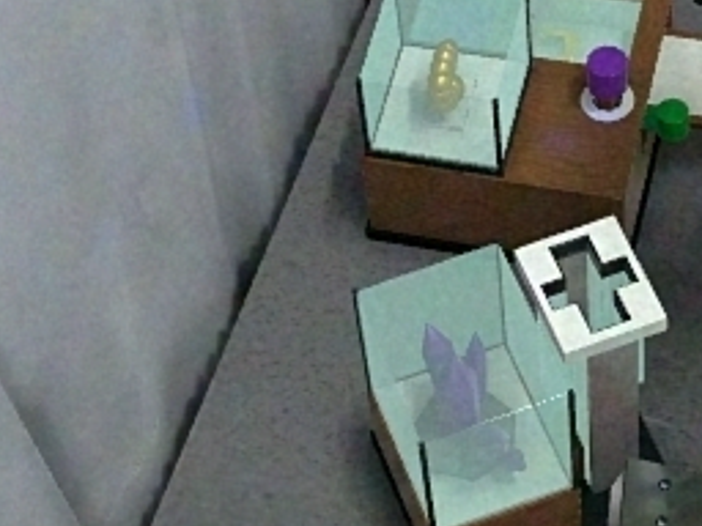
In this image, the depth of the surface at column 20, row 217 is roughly 3.9 feet.
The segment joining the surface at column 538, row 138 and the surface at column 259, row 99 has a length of 0.6 feet.
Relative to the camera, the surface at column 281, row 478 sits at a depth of 4.7 feet.
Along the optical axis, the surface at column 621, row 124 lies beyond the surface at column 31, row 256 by 0.7 feet.
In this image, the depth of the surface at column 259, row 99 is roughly 4.9 feet.
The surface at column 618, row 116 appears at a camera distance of 4.7 feet.
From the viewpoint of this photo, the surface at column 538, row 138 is 4.7 feet away.
